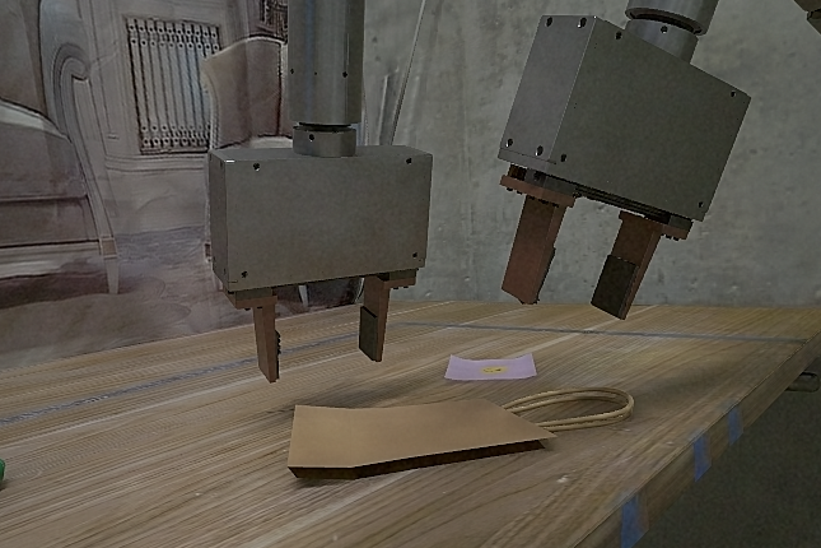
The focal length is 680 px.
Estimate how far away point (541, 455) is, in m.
0.374
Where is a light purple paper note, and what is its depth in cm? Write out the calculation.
Location: (521, 367)
Opposite edges: (448, 367), (534, 366)
Size in pixels = sqrt((534 - 448)^2 + (367 - 366)^2) = 86 px
Real size ≈ 7.6 cm
Distance = focal length * real size / size in pixels = 680 * 7.6 / 86 = 60.1 cm
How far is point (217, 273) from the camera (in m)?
0.450
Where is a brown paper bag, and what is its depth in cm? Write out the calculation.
Location: (460, 425)
Opposite edges: (290, 445), (614, 424)
Size in pixels = sqrt((614 - 290)^2 + (445 - 424)^2) = 325 px
Real size ≈ 19.6 cm
Distance = focal length * real size / size in pixels = 680 * 19.6 / 325 = 41.0 cm
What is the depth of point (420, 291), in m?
1.237
